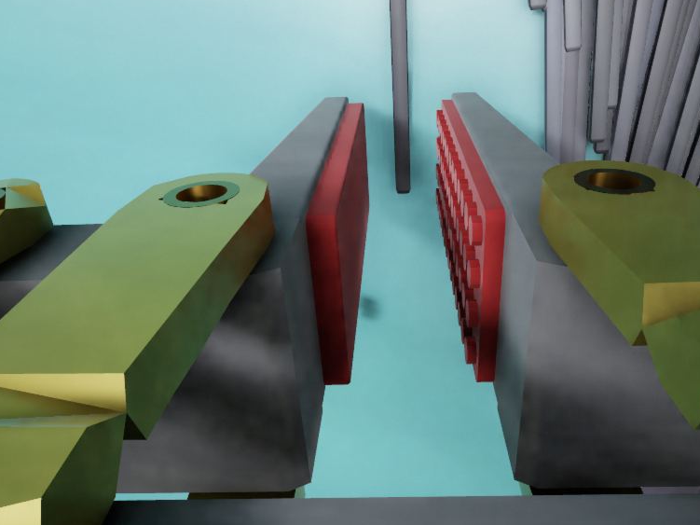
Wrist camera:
Q1. am i right that point column 182, row 14 is further from camera than point column 76, row 324
A1. Yes

Q2. Estimate the camera's range to the dark grey strip at column 397, row 9. [centimetres]
A2. 10.7 centimetres

Q3. From this vantage point, how far off is point column 459, row 89? [centimetres]
A3. 11.5 centimetres

Q4. What's the distance from my viewpoint to point column 136, row 188? [centimetres]
A4. 13.2 centimetres

